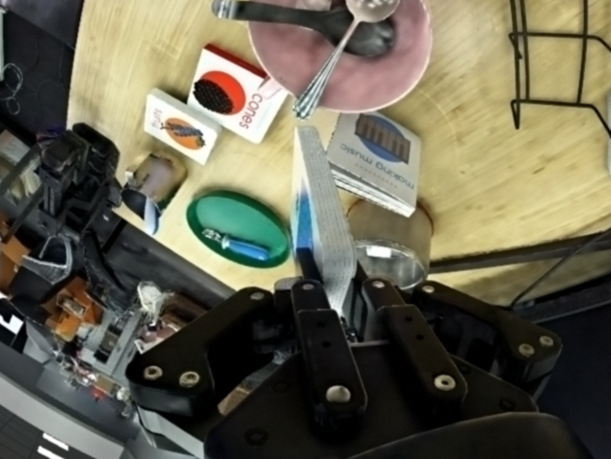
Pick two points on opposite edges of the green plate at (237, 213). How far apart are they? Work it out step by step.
Physical size: about 18.3 cm
Opposite edges: (189, 203), (289, 253)
Size in the image = sqrt((289 - 189)^2 + (253 - 203)^2) = 112 px
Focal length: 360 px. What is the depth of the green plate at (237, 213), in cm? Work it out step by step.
Depth = focal length * physical size / size in the image = 360 * 18.3 / 112 = 58.8 cm
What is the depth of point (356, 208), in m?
0.423
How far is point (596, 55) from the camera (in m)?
0.180
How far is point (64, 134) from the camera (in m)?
0.450
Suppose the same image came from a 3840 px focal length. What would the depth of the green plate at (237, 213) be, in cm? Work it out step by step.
Depth = focal length * physical size / size in the image = 3840 * 18.3 / 112 = 627.4 cm
